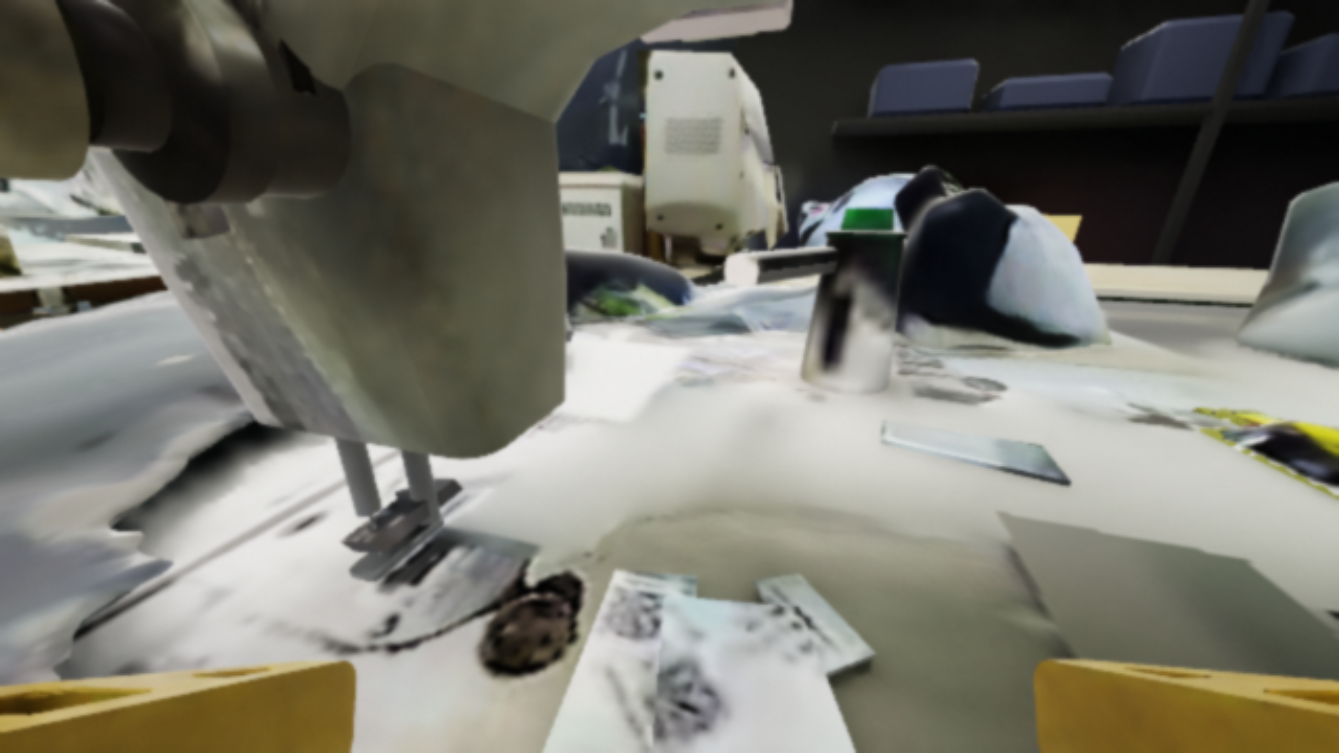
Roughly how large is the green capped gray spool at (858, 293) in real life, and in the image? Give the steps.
Real span ≈ 12.4 cm
Edges: (842, 393), (873, 207)
Span in the image = √((873 - 842)² + (393 - 207)²) = 189 px
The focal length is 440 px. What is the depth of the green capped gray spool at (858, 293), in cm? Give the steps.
Depth = focal length · real span / span in the image = 440 · 12.4 / 189 = 28.9 cm
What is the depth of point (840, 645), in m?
0.124
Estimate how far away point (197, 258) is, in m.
0.093
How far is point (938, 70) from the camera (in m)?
1.426
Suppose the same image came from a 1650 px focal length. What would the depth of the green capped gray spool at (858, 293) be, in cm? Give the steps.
Depth = focal length · real span / span in the image = 1650 · 12.4 / 189 = 108.3 cm
